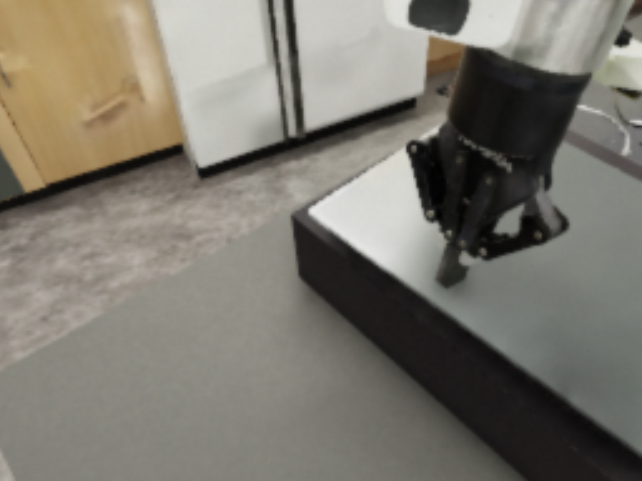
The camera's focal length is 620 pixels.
Q1. How far back from the lens is the kitchen cabinet door at column 58, row 56?
A1. Somewhere near 1.813m.

Q2. Of the spot at column 590, row 16 and the black box at column 432, row 354, which is a longer way from the camera?
A2. The farther one is the black box at column 432, row 354.

Q3. The spot at column 570, row 11 and the spot at column 169, row 344: how much farther off is the second one?
A3. By about 0.309m.

Q4. Please tell me the depth of the spot at column 573, row 294 as seen from the camera.
A4. Depth: 0.455m.

Q5. Depth to the spot at column 58, row 201, please.
A5. The depth is 2.154m.

Q6. how far away is the spot at column 106, row 199 from the camera in this shot
A6. Looks like 2.148m.

